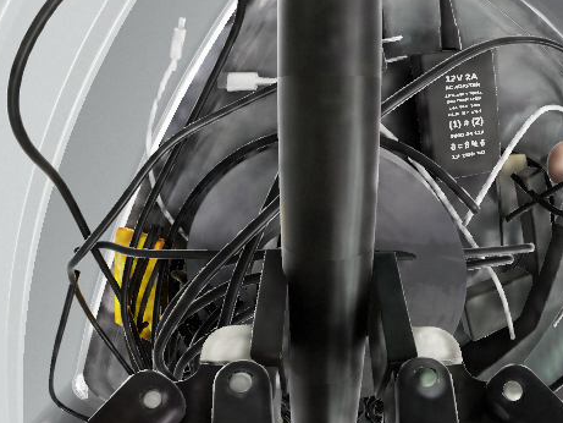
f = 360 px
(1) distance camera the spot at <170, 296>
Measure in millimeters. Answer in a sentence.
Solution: Measured from the camera, the spot at <170, 296> is 226 mm away.
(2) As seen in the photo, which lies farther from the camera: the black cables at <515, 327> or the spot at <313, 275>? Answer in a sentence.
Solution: In this photo, of the black cables at <515, 327> and the spot at <313, 275>, the more distant one is the black cables at <515, 327>.
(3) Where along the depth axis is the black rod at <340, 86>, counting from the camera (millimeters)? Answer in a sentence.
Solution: The black rod at <340, 86> has a depth from the camera of 69 mm.
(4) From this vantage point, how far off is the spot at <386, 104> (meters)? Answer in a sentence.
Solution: The spot at <386, 104> has a depth from the camera of 0.145 m.
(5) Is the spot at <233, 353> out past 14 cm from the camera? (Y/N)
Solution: N
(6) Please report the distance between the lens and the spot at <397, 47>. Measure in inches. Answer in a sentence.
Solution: The distance between the lens and the spot at <397, 47> is 8.5 in.
